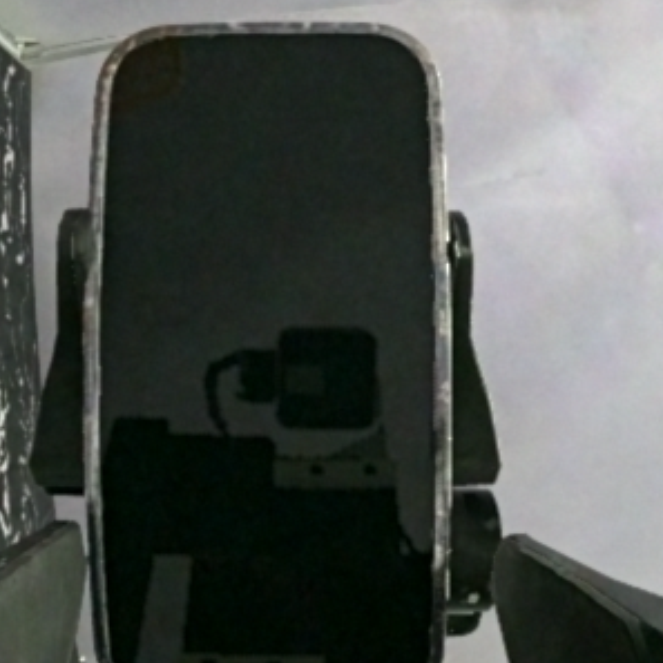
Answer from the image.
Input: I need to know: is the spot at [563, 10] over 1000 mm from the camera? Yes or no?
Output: no
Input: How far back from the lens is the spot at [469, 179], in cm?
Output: Around 75.6 cm.
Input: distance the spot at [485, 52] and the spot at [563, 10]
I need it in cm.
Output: Just about 12.5 cm.
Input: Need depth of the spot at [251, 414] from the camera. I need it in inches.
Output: Around 5.7 in.
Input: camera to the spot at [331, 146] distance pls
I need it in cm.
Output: It's 15.0 cm away.
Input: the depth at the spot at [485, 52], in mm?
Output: It's 783 mm away.
